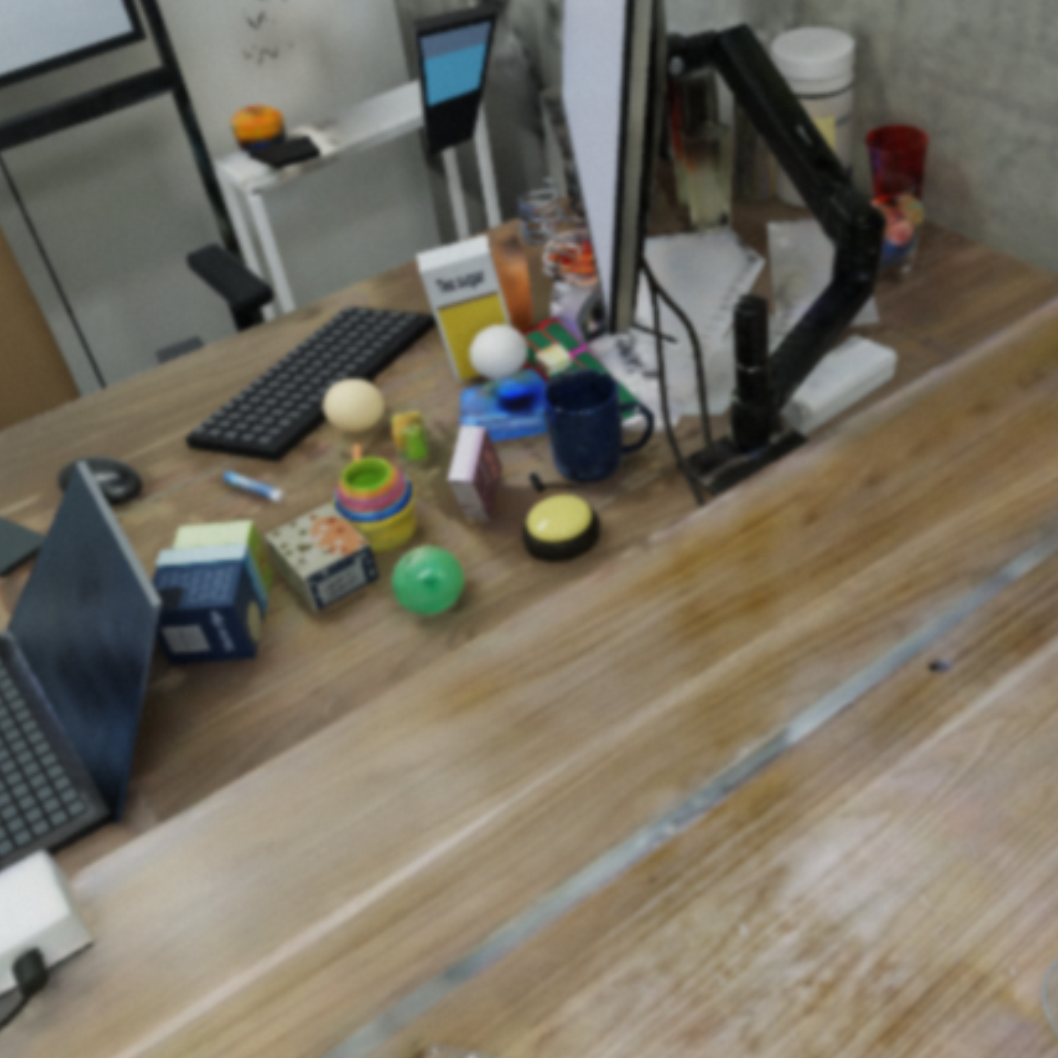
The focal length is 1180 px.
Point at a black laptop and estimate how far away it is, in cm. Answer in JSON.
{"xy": [40, 779], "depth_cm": 107.8}
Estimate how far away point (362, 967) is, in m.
0.85
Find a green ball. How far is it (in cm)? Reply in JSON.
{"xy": [422, 581], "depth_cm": 114.6}
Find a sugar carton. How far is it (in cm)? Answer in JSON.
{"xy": [454, 271], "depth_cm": 136.3}
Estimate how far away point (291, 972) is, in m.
0.86
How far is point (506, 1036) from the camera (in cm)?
80.7
